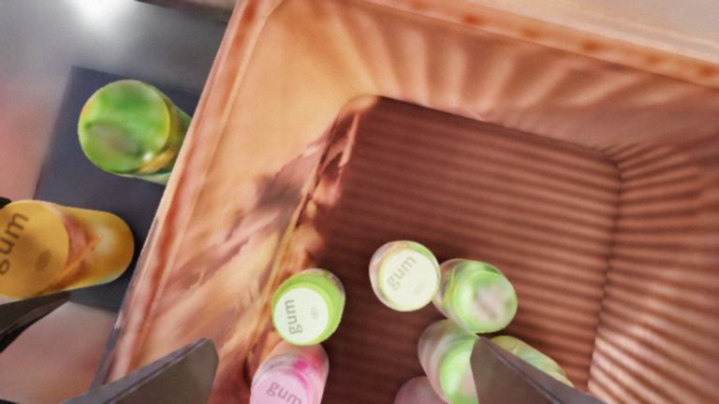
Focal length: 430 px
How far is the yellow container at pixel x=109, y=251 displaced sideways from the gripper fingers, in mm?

About 186 mm to the left, I think.

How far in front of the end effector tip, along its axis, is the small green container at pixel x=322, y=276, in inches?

Roughly 5.1 in ahead of the tips.

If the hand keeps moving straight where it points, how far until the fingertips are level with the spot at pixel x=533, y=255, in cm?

Looks like 18.1 cm.

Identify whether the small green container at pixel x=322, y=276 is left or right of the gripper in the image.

Hmm, left.

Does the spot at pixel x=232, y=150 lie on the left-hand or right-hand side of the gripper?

Hmm, left.

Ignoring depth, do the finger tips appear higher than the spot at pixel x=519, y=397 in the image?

Yes.

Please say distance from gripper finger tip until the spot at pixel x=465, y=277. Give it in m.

0.171 m in a straight line.

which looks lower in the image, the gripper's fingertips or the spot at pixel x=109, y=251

In the image, the gripper's fingertips appear lower than the spot at pixel x=109, y=251.

